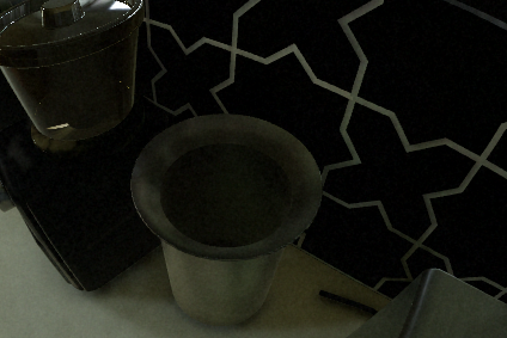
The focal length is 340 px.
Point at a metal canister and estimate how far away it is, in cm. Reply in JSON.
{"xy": [257, 201], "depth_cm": 30.9}
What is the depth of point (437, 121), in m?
0.20
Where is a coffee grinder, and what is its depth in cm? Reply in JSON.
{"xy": [65, 61], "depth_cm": 18.4}
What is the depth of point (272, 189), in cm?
28.3
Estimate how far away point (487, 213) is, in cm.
20.0
